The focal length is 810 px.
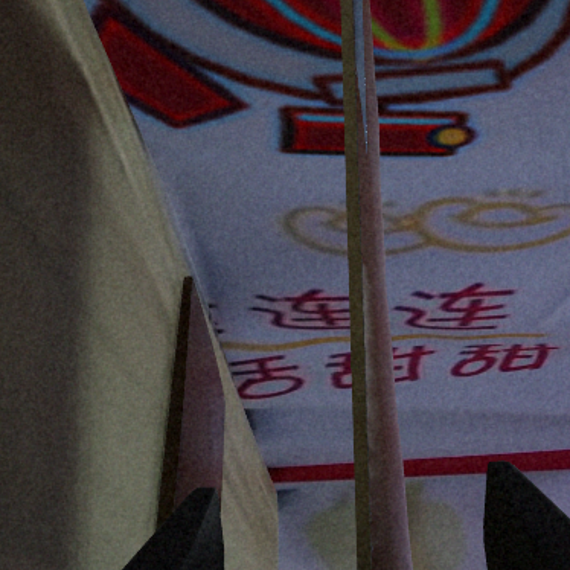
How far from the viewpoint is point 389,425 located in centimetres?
12.4

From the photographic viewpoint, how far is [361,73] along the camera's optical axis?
127 mm

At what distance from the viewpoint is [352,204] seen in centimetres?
12.3

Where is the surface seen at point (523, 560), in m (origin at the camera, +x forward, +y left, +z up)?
(0.089, -0.026, -0.030)

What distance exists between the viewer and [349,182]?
12.3cm

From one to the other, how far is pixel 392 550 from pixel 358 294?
3.7 cm

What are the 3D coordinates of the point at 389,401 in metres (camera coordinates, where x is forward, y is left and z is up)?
(0.126, -0.016, -0.018)

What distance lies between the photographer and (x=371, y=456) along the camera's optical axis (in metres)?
0.116

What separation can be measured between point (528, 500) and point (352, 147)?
0.191 feet

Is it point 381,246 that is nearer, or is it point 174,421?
point 381,246

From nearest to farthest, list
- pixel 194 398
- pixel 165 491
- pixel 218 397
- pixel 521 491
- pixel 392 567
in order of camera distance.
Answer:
1. pixel 521 491
2. pixel 392 567
3. pixel 165 491
4. pixel 194 398
5. pixel 218 397

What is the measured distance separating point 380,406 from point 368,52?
2.36 inches

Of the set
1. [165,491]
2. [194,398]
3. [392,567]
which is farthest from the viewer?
[194,398]

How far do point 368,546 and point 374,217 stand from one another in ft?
0.161

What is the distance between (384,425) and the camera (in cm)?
12.1

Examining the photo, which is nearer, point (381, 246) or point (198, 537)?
point (198, 537)

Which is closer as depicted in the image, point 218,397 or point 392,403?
point 392,403

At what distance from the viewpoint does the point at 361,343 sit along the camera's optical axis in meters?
0.119

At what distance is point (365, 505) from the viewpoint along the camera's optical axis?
11.4cm

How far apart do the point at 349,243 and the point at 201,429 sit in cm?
25.8

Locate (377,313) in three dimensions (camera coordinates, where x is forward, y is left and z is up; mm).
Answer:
(124, -14, -4)

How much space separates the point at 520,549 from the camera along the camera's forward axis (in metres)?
0.090

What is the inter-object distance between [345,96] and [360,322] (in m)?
0.036
